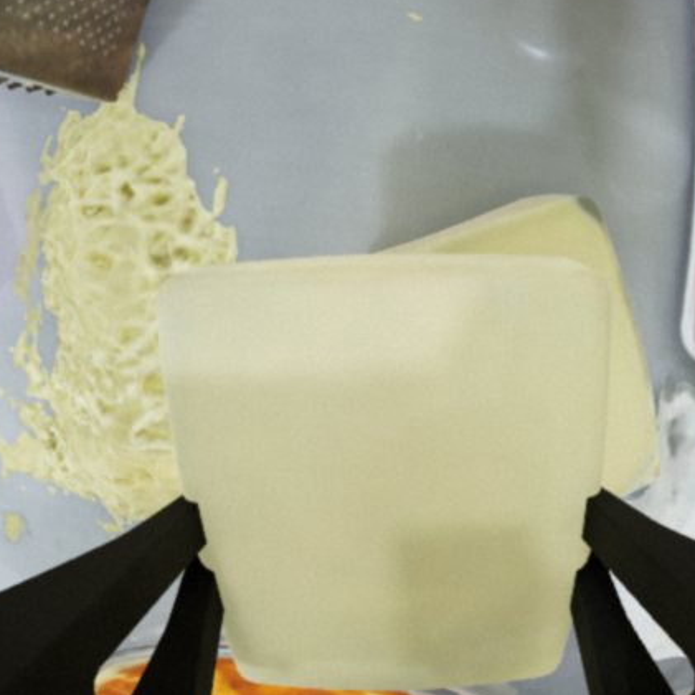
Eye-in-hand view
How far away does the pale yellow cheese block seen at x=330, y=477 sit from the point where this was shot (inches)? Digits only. 3.6
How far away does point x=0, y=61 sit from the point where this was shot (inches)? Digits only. 4.8
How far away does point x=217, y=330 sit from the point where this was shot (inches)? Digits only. 3.3
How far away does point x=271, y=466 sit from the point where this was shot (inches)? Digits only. 3.6
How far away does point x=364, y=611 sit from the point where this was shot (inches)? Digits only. 3.9
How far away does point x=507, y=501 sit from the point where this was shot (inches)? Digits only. 3.5
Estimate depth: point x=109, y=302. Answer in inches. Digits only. 7.5
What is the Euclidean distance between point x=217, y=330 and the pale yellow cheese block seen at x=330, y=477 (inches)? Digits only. 1.2
